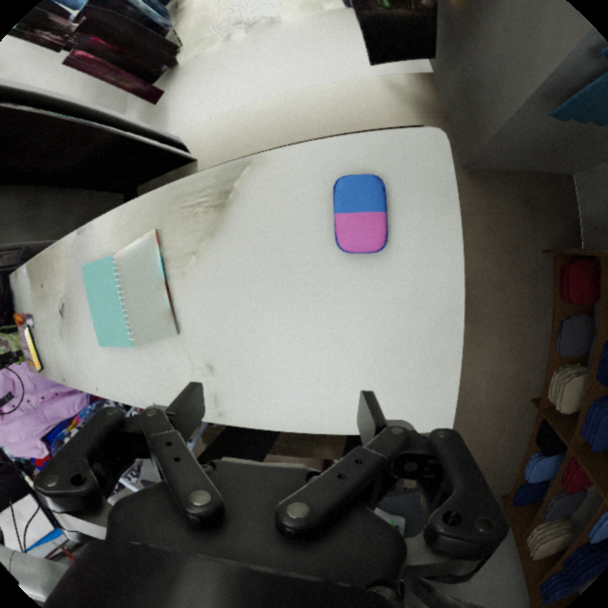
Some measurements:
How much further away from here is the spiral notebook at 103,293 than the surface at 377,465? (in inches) ~14.6 inches
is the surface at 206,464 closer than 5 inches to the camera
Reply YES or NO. YES
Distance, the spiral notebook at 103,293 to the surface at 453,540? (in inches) ~23.5 inches
